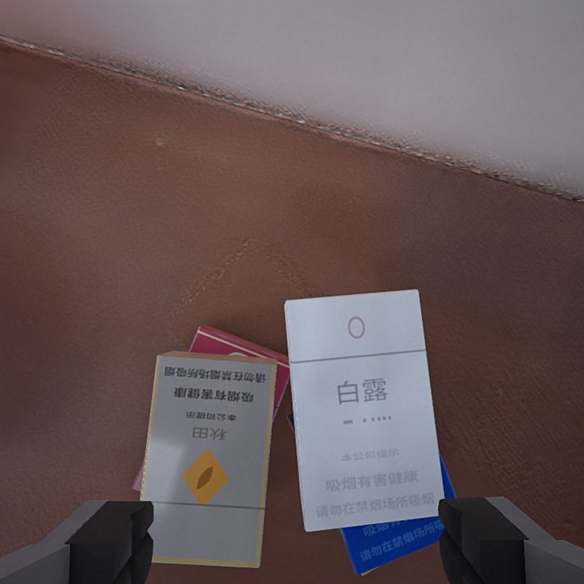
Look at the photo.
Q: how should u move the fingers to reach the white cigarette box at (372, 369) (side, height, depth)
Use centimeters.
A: Right by 3.1 cm, up by 2.9 cm and forward by 4.8 cm.
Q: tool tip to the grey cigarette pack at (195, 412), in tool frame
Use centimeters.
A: Left by 4.5 cm, up by 0.7 cm and forward by 6.7 cm.
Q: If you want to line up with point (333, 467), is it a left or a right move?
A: Right.
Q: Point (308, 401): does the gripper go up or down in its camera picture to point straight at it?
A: Up.
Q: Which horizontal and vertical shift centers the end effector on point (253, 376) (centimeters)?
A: Left by 1.9 cm and up by 2.3 cm.
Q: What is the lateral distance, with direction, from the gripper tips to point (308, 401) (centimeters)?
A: Right by 0.5 cm.
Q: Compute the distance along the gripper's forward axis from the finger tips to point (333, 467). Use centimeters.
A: 4.7 cm.
